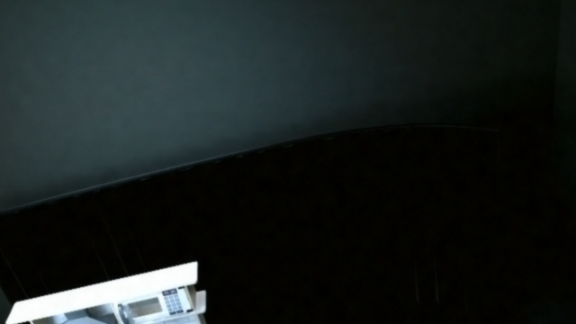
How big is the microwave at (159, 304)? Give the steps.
Physical span ~ 25.8 cm
Endpoints: (118, 314), (187, 298)
Apparent span = sqrt((187 - 118)**2 + (314 - 298)**2) = 71 px
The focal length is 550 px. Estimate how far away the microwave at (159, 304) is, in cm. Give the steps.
Depth = focal length * physical span / apparent span = 550 * 25.8 / 71 = 199.9 cm
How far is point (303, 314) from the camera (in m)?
3.14
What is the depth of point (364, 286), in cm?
306.3
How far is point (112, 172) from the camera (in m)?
3.19
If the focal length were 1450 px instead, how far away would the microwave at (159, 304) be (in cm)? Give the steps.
Depth = focal length * physical span / apparent span = 1450 * 25.8 / 71 = 526.9 cm
